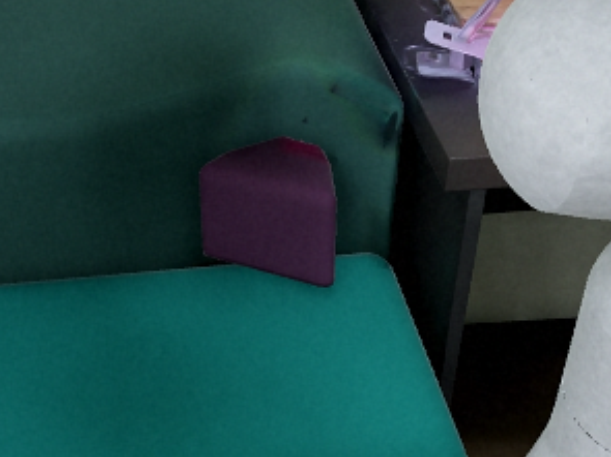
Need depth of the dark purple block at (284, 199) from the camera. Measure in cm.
114.1 centimeters
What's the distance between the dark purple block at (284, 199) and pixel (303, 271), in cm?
8.8 centimeters
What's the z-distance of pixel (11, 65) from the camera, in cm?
118.3 centimeters
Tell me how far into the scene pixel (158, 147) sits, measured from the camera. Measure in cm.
116.5 centimeters
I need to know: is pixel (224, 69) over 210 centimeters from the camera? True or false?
false
